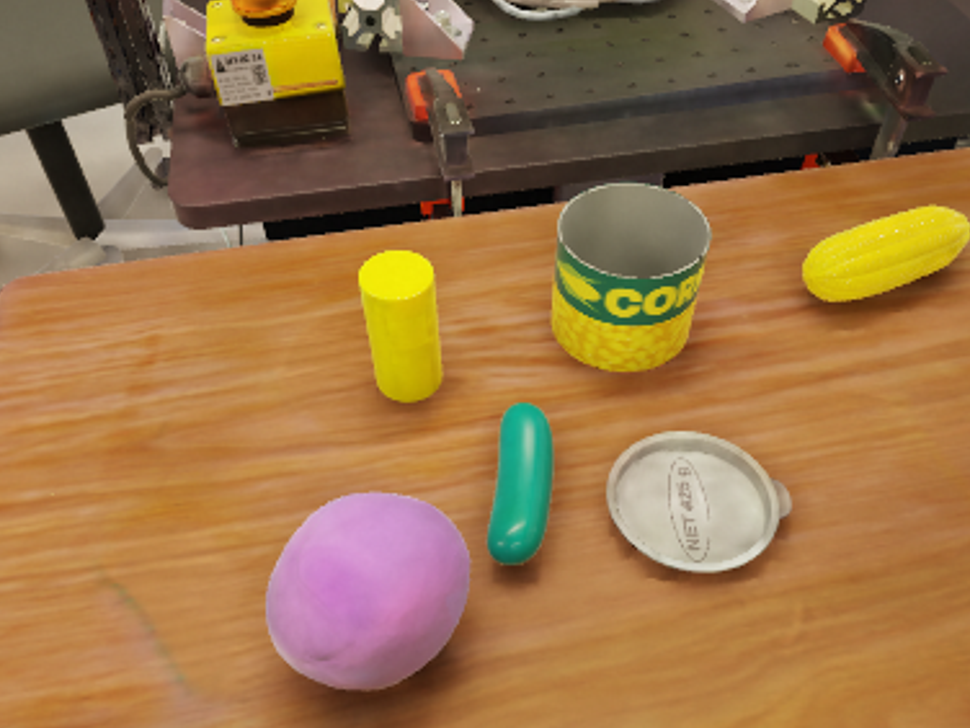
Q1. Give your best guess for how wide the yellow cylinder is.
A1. 2.8 centimeters

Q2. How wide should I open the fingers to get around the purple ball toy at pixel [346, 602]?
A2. 6.1 centimeters

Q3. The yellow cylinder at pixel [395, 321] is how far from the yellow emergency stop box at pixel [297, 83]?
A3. 22.9 centimeters

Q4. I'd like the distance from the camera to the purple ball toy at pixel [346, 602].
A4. 26.6 centimeters

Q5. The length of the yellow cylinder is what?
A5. 6.6 centimeters

